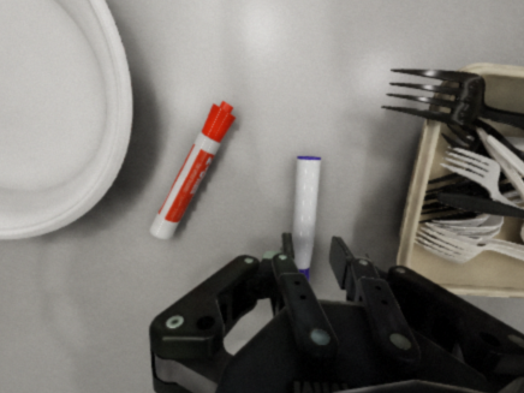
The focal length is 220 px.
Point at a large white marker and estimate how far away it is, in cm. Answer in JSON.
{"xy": [307, 213], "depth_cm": 18.0}
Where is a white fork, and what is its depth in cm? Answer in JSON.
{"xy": [488, 182], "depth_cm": 16.3}
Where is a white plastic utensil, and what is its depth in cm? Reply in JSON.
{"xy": [520, 185], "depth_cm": 17.7}
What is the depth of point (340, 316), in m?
0.087
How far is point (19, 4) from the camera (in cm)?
15.7
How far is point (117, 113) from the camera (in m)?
0.151
